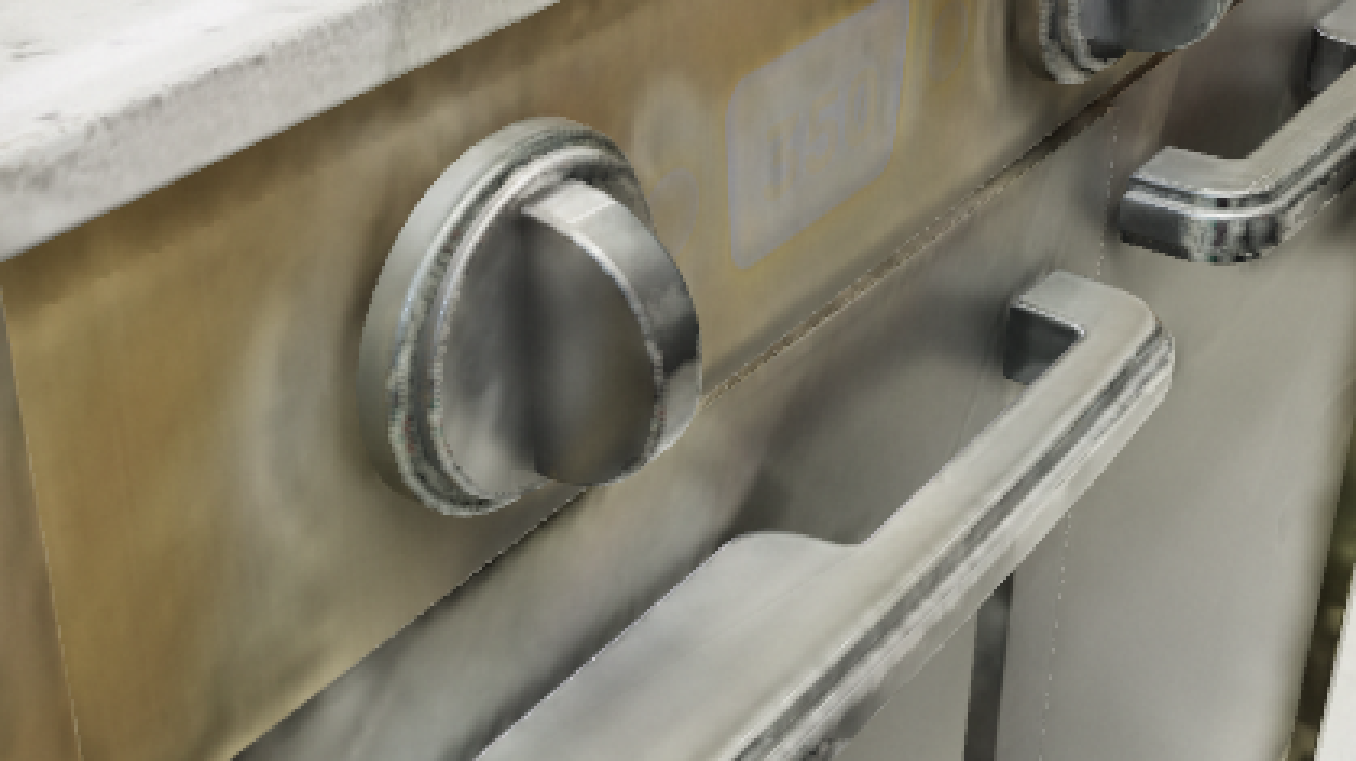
Query: Teleop here, how wide is the oven knob at column 519, row 396 so I can set the jaws? Measure in inches.
Result: 1.4 in.
Query: Please report the distance between the lens and the oven knob at column 519, row 396. Measure in inches.
Result: 9.8 in.
